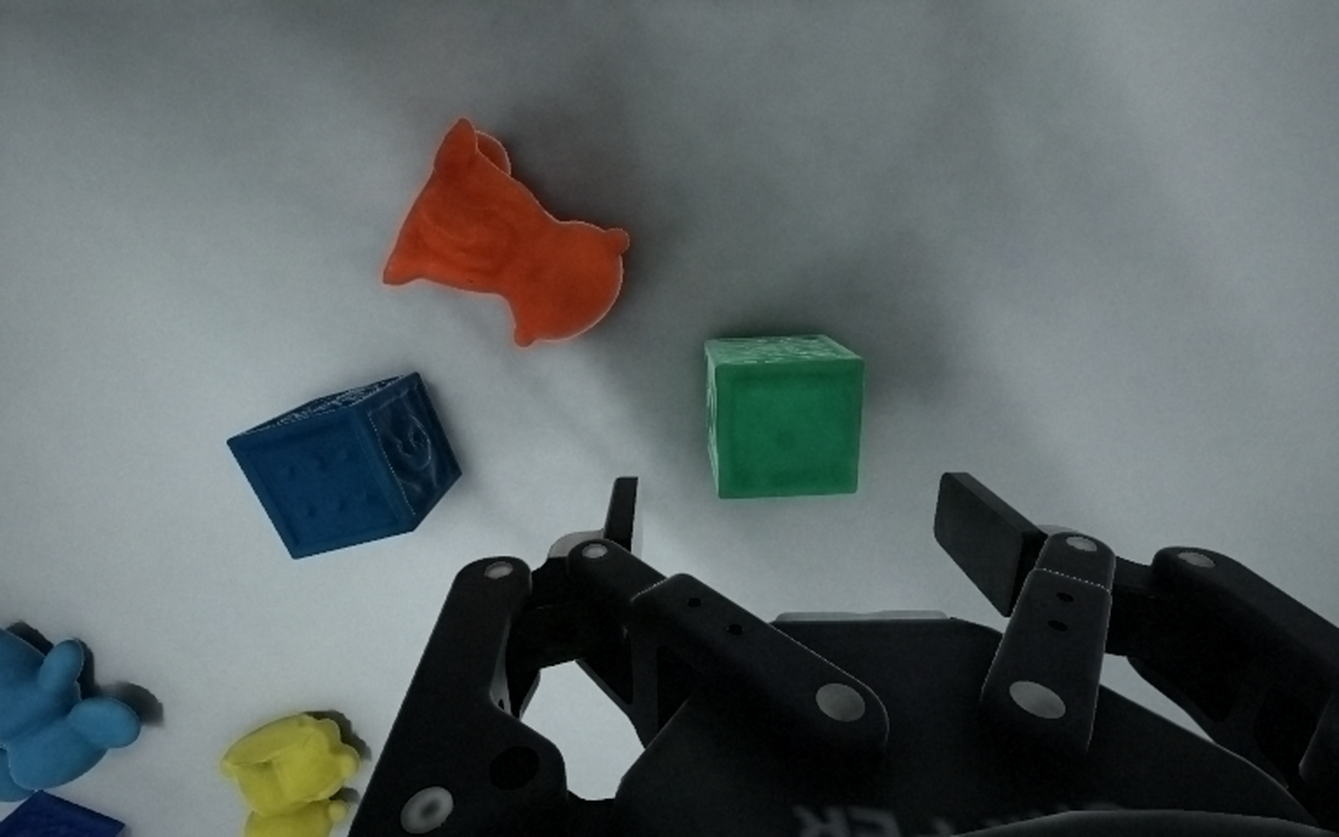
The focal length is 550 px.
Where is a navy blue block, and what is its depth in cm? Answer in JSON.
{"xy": [344, 471], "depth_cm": 21.3}
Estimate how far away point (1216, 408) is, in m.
0.260
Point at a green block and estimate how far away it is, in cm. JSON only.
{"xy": [816, 387], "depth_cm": 20.2}
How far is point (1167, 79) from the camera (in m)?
0.218
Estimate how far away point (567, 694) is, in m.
0.313
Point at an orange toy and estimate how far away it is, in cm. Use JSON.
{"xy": [464, 224], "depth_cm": 19.6}
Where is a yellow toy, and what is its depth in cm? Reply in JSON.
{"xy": [276, 789], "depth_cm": 29.7}
